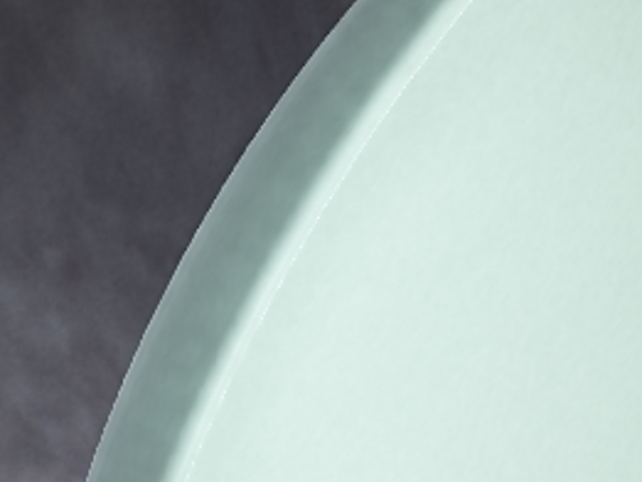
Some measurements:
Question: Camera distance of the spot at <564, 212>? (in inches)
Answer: 6.2 in

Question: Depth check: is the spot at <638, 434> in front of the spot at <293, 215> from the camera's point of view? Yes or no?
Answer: no

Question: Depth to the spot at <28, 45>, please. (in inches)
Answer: 8.2 in

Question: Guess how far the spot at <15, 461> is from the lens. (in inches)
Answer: 9.1 in

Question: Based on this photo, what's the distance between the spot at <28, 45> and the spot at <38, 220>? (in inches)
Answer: 1.3 in

